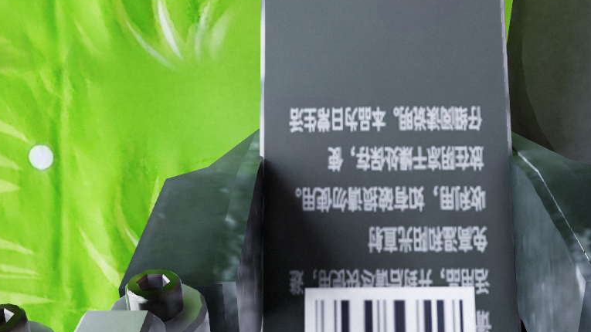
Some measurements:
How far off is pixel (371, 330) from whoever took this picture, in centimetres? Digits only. 10.5
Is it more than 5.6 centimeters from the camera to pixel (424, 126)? yep
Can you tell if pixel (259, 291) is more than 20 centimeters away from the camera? nope
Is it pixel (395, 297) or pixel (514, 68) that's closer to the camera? pixel (395, 297)
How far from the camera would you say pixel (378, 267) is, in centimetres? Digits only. 10.6
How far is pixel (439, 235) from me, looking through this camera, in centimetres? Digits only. 10.7
